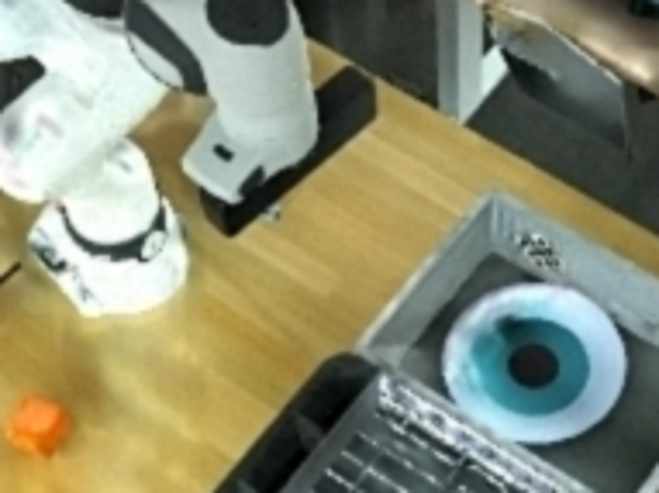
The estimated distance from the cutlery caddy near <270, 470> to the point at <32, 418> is 0.3 metres.
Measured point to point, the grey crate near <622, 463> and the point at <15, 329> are 0.8 metres apart.
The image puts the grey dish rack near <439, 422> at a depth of 1.8 metres.
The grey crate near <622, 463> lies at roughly 1.8 metres from the camera.
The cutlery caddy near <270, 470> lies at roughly 1.8 metres from the camera.
